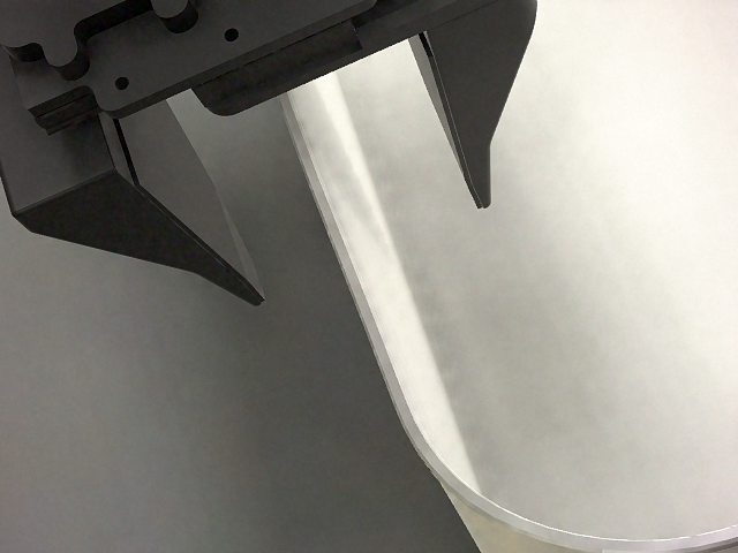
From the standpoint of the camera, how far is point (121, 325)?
432 mm

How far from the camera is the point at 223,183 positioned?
0.453m

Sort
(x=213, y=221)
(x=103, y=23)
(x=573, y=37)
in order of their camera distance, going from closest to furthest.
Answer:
(x=103, y=23), (x=213, y=221), (x=573, y=37)

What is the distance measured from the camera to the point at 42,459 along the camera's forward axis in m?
0.414

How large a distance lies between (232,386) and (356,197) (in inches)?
2.64

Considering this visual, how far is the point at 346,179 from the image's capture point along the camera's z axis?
37.1cm

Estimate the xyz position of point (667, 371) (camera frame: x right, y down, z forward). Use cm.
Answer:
(6.6, 2.1, 39.5)

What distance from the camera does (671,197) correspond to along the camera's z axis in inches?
16.62

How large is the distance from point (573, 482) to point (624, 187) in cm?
8.1

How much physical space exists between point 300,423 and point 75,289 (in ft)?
0.239

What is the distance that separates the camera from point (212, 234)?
35.6cm

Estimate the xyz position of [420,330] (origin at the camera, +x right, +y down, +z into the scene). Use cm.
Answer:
(1.1, 1.2, 39.6)

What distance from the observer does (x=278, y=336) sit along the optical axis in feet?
1.386

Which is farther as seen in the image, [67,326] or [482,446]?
[67,326]

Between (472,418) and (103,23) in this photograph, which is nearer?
(103,23)

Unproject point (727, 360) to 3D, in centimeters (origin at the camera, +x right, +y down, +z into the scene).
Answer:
(8.0, 1.9, 39.4)

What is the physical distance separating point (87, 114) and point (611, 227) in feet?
0.517

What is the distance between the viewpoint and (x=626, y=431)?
388 millimetres

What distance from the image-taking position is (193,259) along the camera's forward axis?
0.350 m

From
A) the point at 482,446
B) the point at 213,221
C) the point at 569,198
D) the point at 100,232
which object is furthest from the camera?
the point at 569,198

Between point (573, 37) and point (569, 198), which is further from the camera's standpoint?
point (573, 37)

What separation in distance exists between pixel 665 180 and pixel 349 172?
8.7cm
